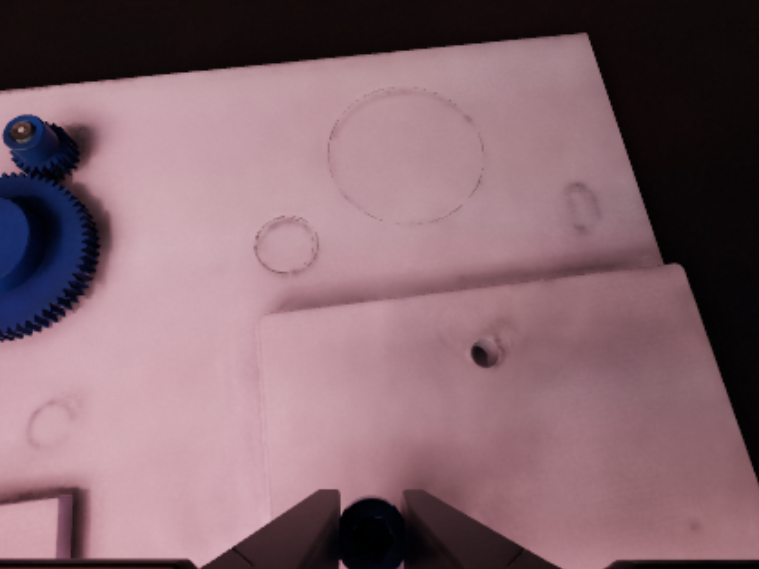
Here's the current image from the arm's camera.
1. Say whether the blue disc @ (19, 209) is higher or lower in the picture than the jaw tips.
Higher
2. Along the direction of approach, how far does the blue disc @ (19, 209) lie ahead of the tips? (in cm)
8.1 cm
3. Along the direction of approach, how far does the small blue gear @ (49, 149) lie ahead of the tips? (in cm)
9.5 cm
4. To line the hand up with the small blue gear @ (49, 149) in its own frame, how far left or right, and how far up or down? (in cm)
11.6 cm to the left; 9.1 cm up
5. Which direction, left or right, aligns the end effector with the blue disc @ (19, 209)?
Left
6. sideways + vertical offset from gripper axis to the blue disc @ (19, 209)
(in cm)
11.8 cm to the left; 6.7 cm up
